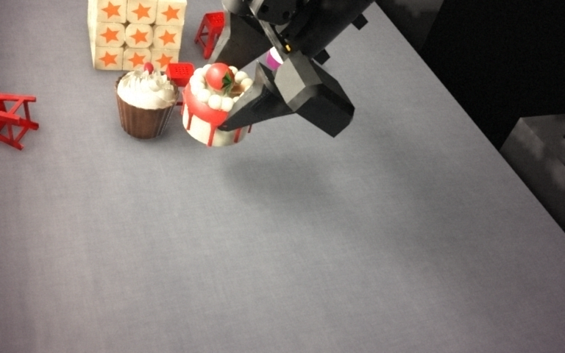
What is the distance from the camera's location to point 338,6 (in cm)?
47.4

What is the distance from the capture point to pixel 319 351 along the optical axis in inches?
18.86

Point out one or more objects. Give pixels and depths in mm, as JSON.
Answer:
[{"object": "red toy stool", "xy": [217, 25], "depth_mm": 696}, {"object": "toy cupcake", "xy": [143, 106], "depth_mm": 562}]

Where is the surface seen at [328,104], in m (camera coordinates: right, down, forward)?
(0.033, -0.052, 0.449)

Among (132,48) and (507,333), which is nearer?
(507,333)

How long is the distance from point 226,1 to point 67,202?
215mm

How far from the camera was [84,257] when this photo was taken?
1.602ft

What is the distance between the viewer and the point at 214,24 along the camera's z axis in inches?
27.38

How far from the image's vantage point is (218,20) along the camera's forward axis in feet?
2.306

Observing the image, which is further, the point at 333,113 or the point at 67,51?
the point at 67,51

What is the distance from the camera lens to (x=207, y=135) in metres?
0.529

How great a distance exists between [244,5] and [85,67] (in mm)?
273

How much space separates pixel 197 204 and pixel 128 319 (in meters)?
0.130

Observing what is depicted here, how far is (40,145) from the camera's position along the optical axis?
1.841 feet

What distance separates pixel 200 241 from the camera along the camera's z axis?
20.75 inches

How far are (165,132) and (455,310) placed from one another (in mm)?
315

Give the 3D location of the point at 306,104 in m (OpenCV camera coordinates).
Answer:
(0.017, -0.050, 0.441)

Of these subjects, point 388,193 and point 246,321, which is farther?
point 388,193
